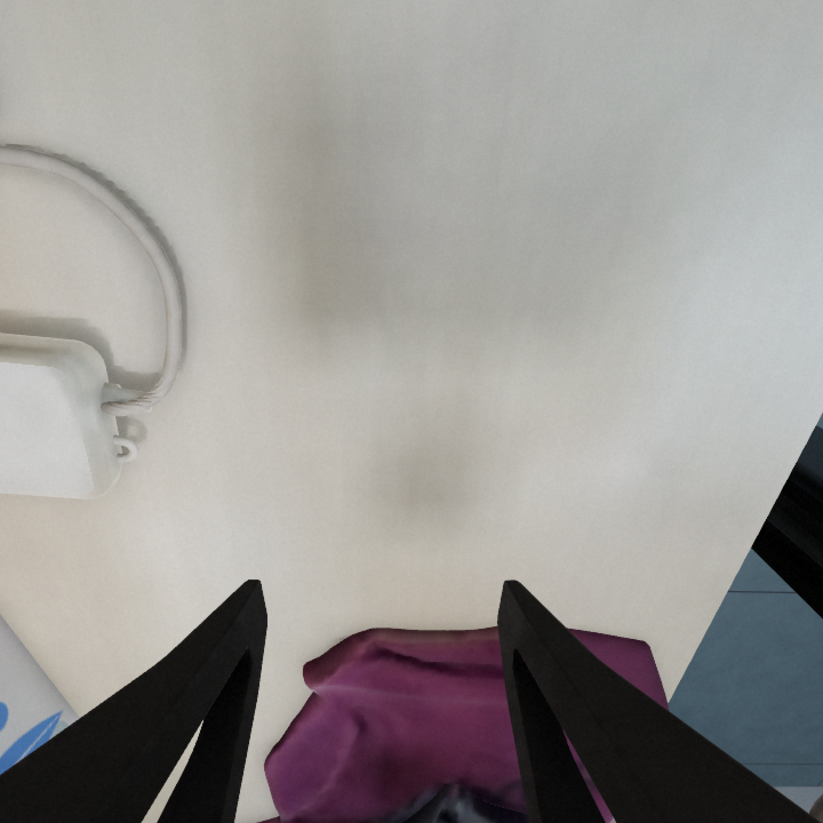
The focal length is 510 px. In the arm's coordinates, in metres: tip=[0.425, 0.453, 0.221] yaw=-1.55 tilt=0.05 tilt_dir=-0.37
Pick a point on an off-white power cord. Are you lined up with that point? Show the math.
Off-white power cord: pixel (156, 396)
Spot straight below the gripper: (378, 380)
Gap right in the picture ≈ -0.098 m
Gap up in the picture ≈ 0.001 m
Picture right, in the arm's axes = (cos(yaw), sin(yaw)) = (cos(-1.55), sin(-1.55)) = (0.021, -1.000)
Picture up, in the arm's axes = (-sin(yaw), cos(yaw)) = (1.000, 0.021)
Move = gap right × picture right + gap up × picture up = -0.098 × (0.021, -1.000) + 0.001 × (1.000, 0.021) = (-0.001, 0.098) m
New position = tip + move = (0.425, 0.453) + (-0.001, 0.098) = (0.424, 0.551) m
Distance to move = √((-0.001)² + 0.098²) = 0.098 m
Lined up (within 0.02 m)? 0.098 ≥ 0.02, so no
